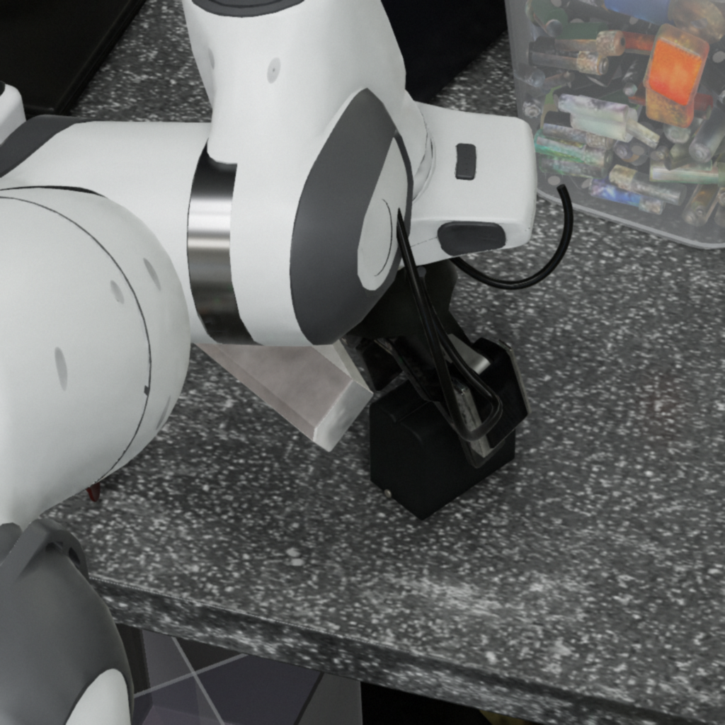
1. How far is pixel [490, 587] from me, looking through this camera? Tell me briefly.
Somewhere near 1.47 m.
2. Tell me the distance between the camera and pixel [125, 473]. Tell me briefly.
1.54 m from the camera.
3. Say which is nearer to the lens: pixel [43, 250] or pixel [579, 251]. Tell me briefly.
pixel [43, 250]
4. For this image, determine the depth of pixel [719, 454]. Tell me briefly.
Around 1.53 m.
5. Range to pixel [512, 94]? Answer in a sentence.
Its depth is about 1.74 m.
6. depth from camera for pixel [120, 224]
Tell me briefly.
Close to 1.00 m.
7. Estimate the real-world distance between pixel [719, 454] and pixel [579, 251]. Answer in a sentence.
My estimate is 0.17 m.
